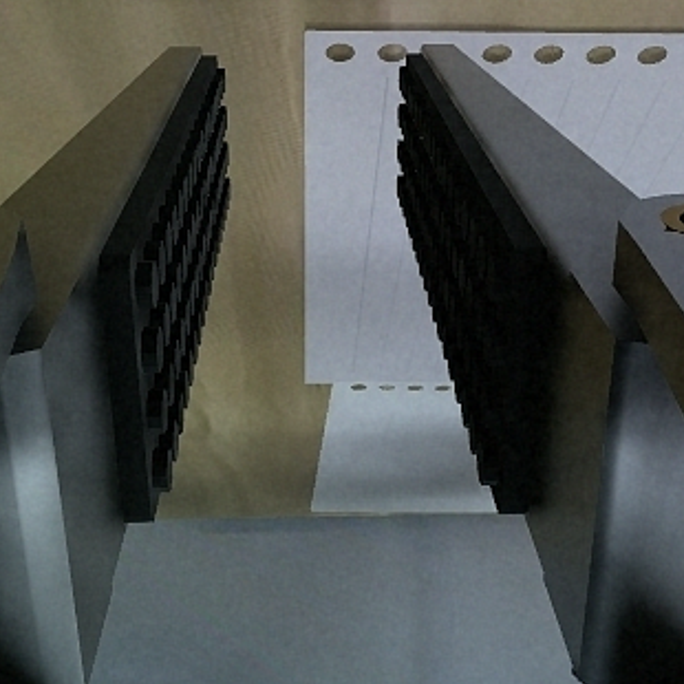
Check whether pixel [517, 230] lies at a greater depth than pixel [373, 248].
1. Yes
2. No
2
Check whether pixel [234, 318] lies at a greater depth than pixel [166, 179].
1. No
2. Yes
2
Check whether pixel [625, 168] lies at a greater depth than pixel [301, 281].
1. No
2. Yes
1
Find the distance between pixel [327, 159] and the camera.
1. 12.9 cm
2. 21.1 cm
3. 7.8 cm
2
